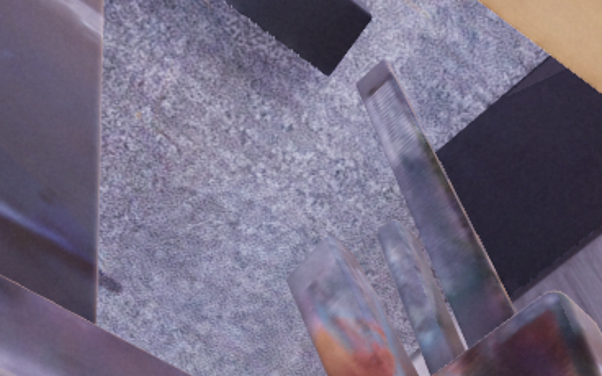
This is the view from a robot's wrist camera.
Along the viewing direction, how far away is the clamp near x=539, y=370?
27.2 cm.
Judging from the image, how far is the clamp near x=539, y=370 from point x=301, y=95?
81.0 cm.
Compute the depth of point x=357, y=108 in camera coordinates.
108.3 cm.
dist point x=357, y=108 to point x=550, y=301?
80.6 cm.
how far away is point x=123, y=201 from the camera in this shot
110.2 cm.
